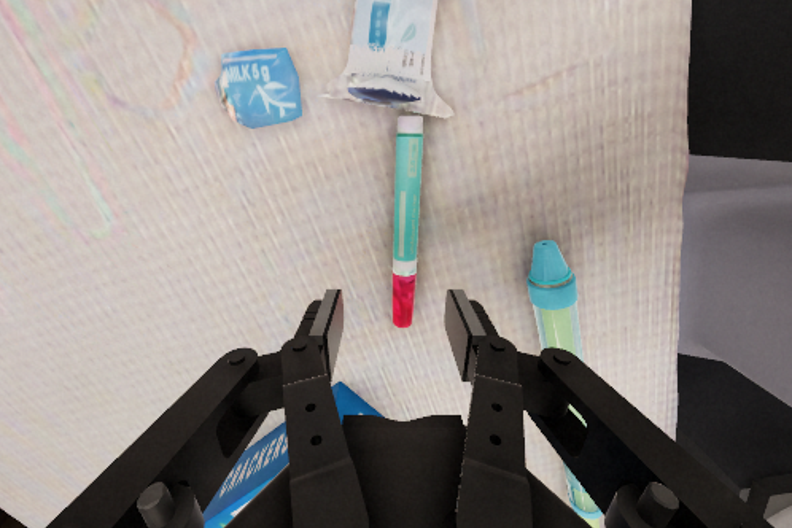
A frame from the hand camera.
Gripper-view vertical move to the small blue packet ... up
lateral move to align with the small blue packet (centimetres) ... 8.2 to the left
the surface at (229, 24) left/right of gripper ... left
the small blue packet z-depth (centimetres) ... 18.1
the surface at (229, 24) along-axis offset from the jaw tips (centimetres) ... 9.2
